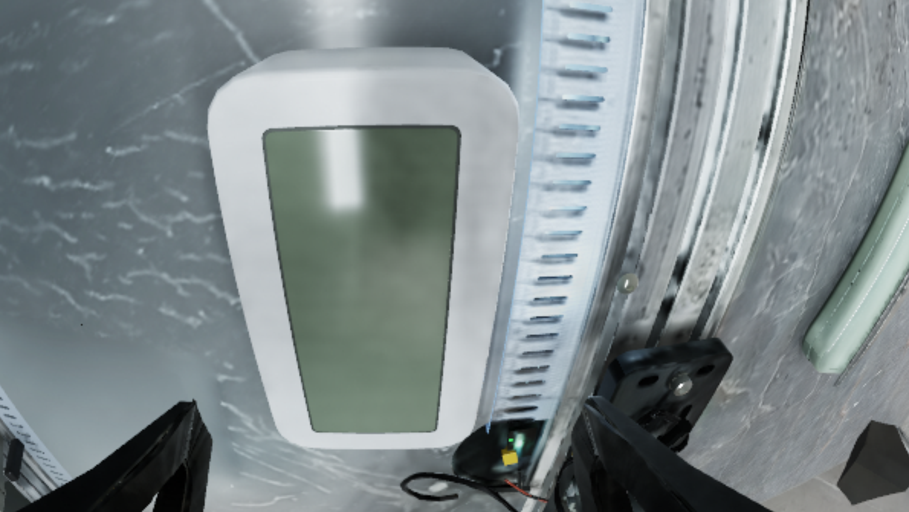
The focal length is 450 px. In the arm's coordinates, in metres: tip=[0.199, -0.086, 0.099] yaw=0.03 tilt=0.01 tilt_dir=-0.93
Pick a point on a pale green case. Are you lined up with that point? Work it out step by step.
Pale green case: at (897, 225)
Spot straight below the gripper: (388, 331)
Error right in the picture ≈ 0.298 m
Error up in the picture ≈ 0.017 m
Picture right, in the arm's axes = (cos(yaw), sin(yaw)) = (cos(0.03), sin(0.03)) = (1.000, 0.030)
Picture up, in the arm's axes = (-sin(yaw), cos(yaw)) = (-0.030, 1.000)
Move = error right × picture right + error up × picture up = 0.298 × (1.000, 0.030) + 0.017 × (-0.030, 1.000) = (0.297, 0.026) m
Goal = tip + move = (0.199, -0.086) + (0.297, 0.026) = (0.496, -0.060) m
Distance to move = √(0.297² + 0.026²) = 0.298 m
Lined up (within 0.02 m)? 0.298 ≥ 0.02, so no
